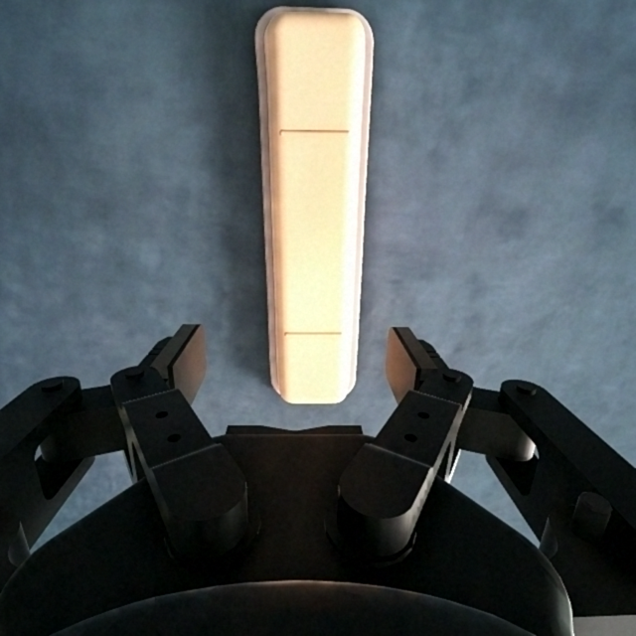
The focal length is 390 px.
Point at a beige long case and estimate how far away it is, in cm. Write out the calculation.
Position in the image: (317, 262)
Endpoints: (314, 7), (314, 403)
Span in the image = 403 − 7 = 396 px
Physical span ≈ 18.7 cm
Distance from the camera = focal length × physical span ÷ span in the image = 390 × 18.7 ÷ 396 = 18.4 cm
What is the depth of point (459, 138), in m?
0.200
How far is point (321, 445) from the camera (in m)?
0.084
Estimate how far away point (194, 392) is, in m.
0.138
